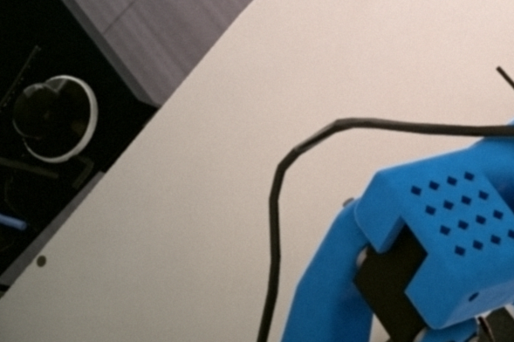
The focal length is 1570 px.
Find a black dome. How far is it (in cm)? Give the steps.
Location: (54, 109)
Edge pixels: (22, 138), (94, 96)
Size in pixels = sqrt((94 - 22)^2 + (138 - 96)^2) = 83 px
Physical size: about 5.1 cm
Distance from the camera = focal length * physical size / size in pixels = 1570 * 5.1 / 83 = 96.5 cm
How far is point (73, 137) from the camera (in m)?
0.910
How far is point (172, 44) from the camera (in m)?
1.802
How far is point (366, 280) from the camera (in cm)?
50.9
